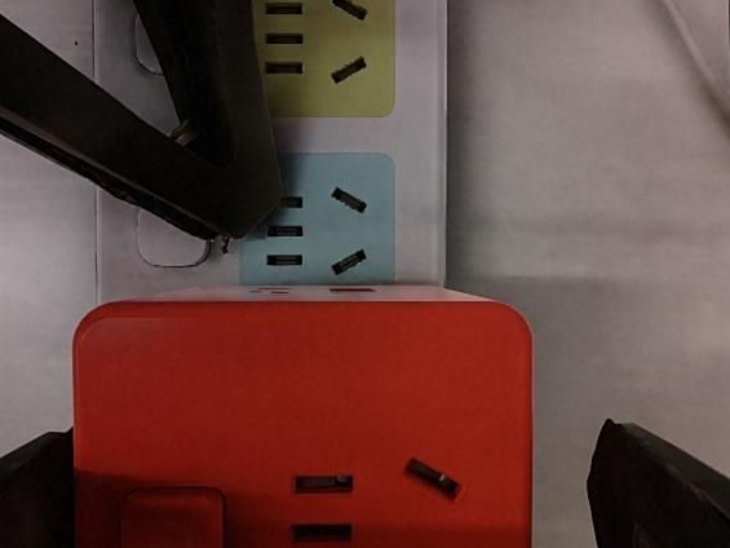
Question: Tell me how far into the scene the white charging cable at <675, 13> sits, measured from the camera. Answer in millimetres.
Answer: Maybe 166 millimetres.

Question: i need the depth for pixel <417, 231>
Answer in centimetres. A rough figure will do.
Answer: Somewhere near 14 centimetres.

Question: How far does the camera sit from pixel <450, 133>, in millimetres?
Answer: It's roughly 169 millimetres from the lens.

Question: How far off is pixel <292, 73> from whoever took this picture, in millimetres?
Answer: Looks like 144 millimetres.

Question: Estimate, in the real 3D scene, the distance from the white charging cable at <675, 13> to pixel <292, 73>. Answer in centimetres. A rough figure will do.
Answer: Just about 10 centimetres.

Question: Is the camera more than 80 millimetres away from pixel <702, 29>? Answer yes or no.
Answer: yes

